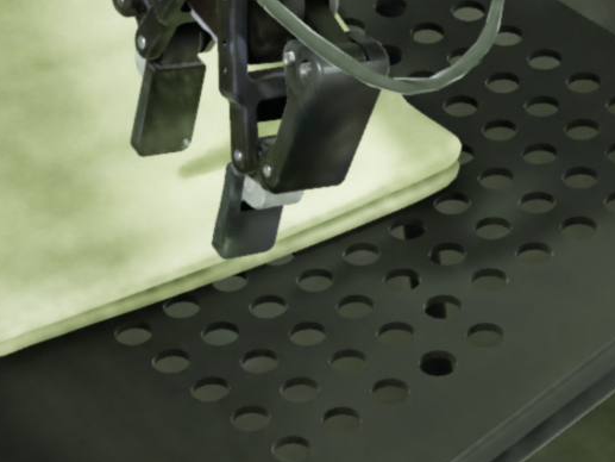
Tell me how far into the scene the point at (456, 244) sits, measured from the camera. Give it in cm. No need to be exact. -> 117 centimetres
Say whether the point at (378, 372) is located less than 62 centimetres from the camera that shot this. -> Nope
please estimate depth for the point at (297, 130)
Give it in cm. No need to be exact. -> 104 centimetres
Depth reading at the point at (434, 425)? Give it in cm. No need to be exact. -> 109 centimetres
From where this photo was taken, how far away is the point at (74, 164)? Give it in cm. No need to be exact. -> 119 centimetres
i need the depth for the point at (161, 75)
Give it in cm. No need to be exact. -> 113 centimetres
